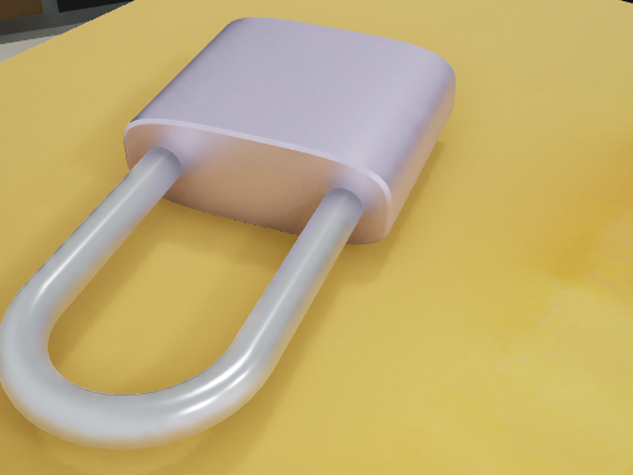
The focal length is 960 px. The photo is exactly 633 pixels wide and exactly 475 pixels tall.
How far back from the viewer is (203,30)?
246mm

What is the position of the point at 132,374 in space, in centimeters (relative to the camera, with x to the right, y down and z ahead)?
(-2.9, 2.2, 15.7)

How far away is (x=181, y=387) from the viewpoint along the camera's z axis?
13.5cm

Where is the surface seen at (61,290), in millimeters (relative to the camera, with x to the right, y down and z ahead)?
(-40, 8, 153)

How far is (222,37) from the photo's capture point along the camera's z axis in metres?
0.202

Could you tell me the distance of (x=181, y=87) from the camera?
185 mm

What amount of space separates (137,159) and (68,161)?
1.01 inches

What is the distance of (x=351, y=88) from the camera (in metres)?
0.182

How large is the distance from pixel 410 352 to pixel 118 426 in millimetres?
51

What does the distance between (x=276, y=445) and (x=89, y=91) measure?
0.366 feet

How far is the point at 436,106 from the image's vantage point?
0.187 m

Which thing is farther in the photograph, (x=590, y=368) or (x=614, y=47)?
(x=614, y=47)

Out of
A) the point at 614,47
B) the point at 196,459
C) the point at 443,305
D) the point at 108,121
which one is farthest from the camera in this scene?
the point at 614,47

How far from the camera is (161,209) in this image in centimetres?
19.0

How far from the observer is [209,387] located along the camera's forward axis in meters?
0.135

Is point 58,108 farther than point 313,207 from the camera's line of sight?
Yes

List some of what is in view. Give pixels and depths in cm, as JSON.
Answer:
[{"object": "padlock", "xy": [317, 163], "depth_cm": 16.8}]

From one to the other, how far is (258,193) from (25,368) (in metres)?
0.056
